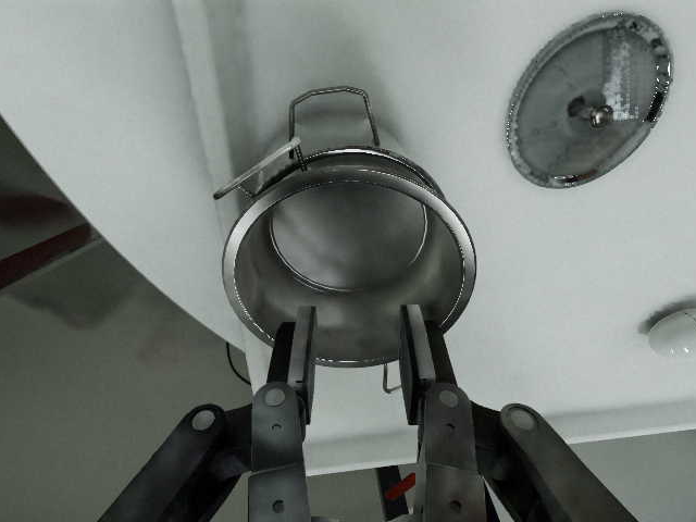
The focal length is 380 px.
Query: If I drew a straight line from the pot lid at (x=587, y=128) to the steel pot at (x=369, y=134), how long would it be in mm? Return JSON.
Result: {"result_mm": 142}
Query: please estimate depth for the steel pot at (x=369, y=134)
Use mm. Return JSON.
Result: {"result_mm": 172}
Query: Which is closer to where the photo was taken from, the toy egg at (x=675, y=330) or the pot lid at (x=587, y=128)? Return JSON.
Result: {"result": "pot lid"}
Query: How much distance separates the camera from pixel (x=426, y=65) in mm? Return JSON.
Result: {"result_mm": 194}
Query: Would pixel (x=7, y=335) be more than 690 mm from the camera in this shot? Return JSON.
Result: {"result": true}
Query: Depth of pixel (x=435, y=101) from the viewer in mm? Return JSON.
Result: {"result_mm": 205}
Query: Check which of pixel (x=566, y=474) and pixel (x=465, y=176) is farther from the camera. Return JSON.
Result: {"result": "pixel (x=465, y=176)"}
Query: Work out how far pixel (x=435, y=101) is from the toy egg at (x=675, y=330). Use mm. Return JSON.
Result: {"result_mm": 289}
